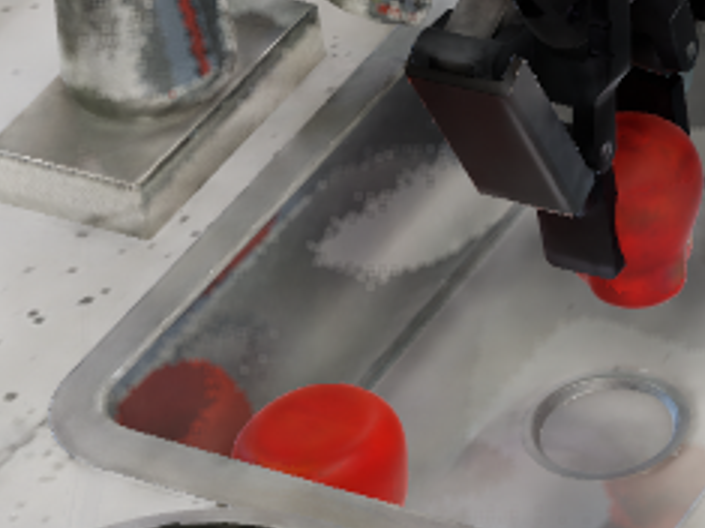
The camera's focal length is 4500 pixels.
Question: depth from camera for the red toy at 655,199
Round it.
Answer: 46 inches

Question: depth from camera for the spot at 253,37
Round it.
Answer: 48 inches

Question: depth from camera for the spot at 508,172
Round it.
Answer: 44 inches

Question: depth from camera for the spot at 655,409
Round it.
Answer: 48 inches

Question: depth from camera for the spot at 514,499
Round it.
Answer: 47 inches

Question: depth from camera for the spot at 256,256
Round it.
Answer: 47 inches

